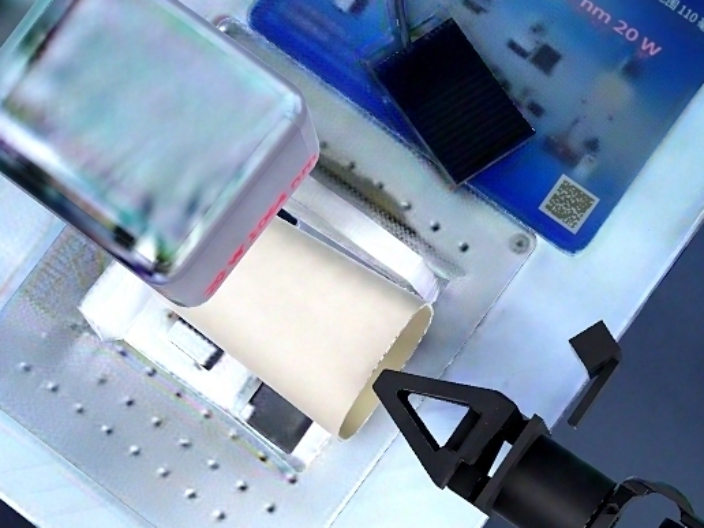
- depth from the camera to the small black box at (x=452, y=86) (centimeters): 136
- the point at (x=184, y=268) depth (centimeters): 83
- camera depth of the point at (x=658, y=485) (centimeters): 118
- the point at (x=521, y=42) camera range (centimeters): 139
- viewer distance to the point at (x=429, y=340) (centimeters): 136
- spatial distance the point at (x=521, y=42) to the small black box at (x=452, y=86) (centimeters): 7
